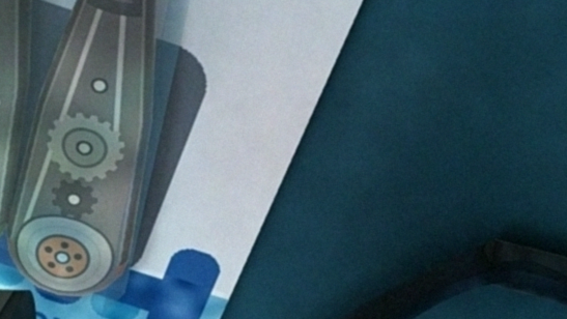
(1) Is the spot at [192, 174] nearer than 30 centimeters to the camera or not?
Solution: Yes
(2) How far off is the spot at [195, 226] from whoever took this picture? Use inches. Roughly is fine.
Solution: 10 inches
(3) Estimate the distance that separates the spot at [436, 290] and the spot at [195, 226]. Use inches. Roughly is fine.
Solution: 2 inches
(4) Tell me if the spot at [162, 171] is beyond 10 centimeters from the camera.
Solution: Yes
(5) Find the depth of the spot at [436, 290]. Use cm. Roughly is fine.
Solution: 24 centimeters
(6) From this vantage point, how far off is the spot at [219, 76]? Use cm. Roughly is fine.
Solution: 24 centimeters
